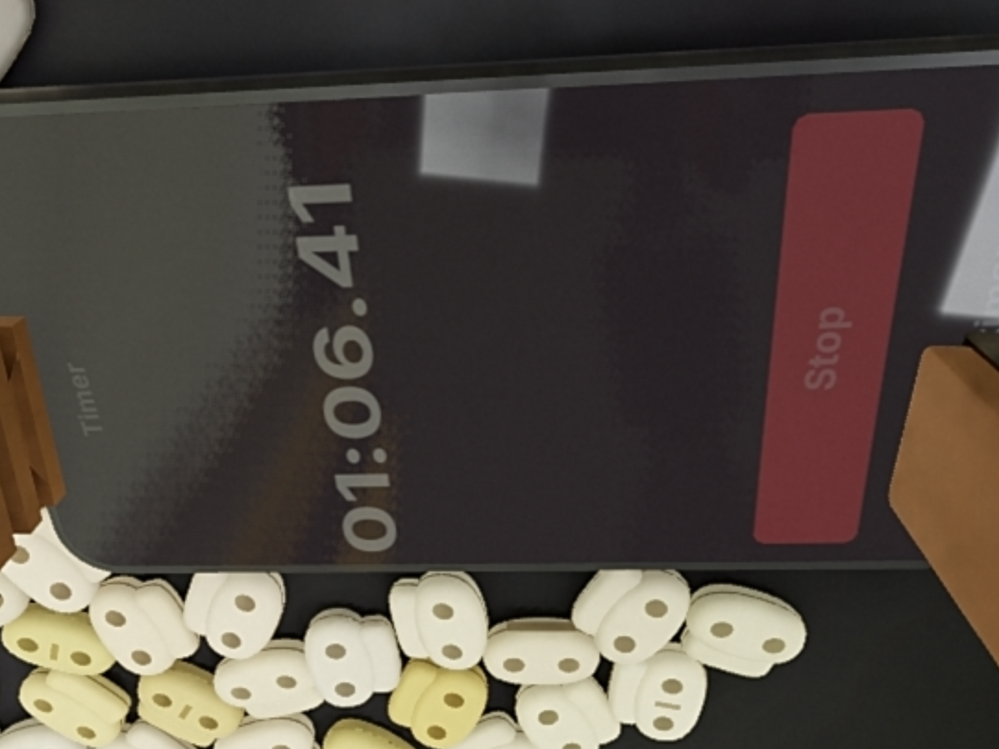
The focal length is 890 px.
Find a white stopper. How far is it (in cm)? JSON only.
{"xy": [435, 629], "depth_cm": 14.9}
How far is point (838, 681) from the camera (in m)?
0.157
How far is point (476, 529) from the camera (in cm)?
13.6
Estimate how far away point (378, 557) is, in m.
0.139
